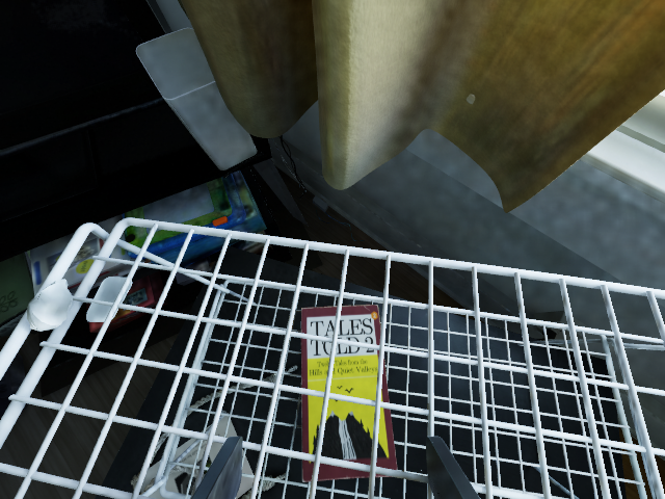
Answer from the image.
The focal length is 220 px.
The distance from the camera to the spot at pixel (293, 306) is 13 cm.
Of the spot at pixel (190, 77) and the white wire shelf near (103, 307), the one sitting further away is the spot at pixel (190, 77).
The picture puts the spot at pixel (155, 159) at a depth of 53 cm.
The direct distance between the white wire shelf near (103, 307) and the spot at pixel (190, 77) works out to 39 cm.
The estimated distance from the spot at pixel (113, 9) to the spot at pixel (106, 312) is 53 cm.
The spot at pixel (113, 9) sits 36 cm from the camera.
The distance of the spot at pixel (42, 221) from the spot at pixel (245, 406) is about 58 cm.
The spot at pixel (245, 406) sits 44 cm from the camera.
